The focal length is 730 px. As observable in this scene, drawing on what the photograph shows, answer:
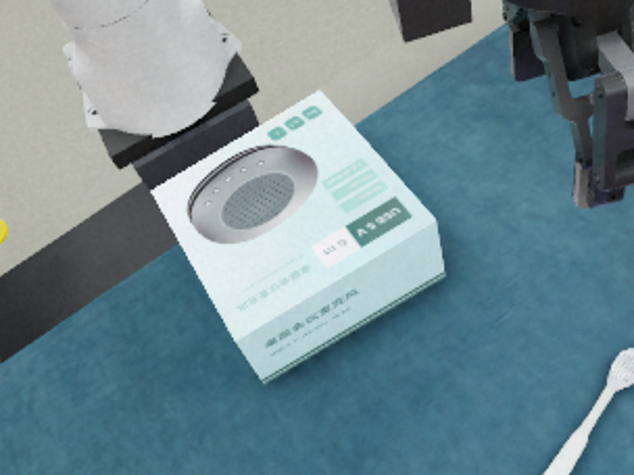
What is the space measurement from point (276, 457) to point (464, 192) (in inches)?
10.73

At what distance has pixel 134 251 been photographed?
1398 millimetres

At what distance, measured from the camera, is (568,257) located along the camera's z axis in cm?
59.8

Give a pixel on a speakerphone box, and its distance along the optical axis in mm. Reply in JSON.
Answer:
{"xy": [267, 263], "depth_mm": 546}

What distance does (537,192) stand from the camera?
63.3 cm

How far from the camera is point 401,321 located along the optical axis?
59.8 cm

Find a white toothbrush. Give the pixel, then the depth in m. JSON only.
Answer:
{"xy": [622, 369], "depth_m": 0.530}

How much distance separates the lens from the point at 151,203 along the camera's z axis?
4.762 ft

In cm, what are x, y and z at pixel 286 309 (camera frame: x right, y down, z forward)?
(-2.4, 5.1, 52.3)

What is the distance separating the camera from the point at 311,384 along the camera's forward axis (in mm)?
586

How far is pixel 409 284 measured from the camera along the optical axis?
58.7 cm

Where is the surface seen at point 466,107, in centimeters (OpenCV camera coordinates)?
(13.4, -12.1, 69.4)

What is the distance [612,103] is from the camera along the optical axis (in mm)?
286
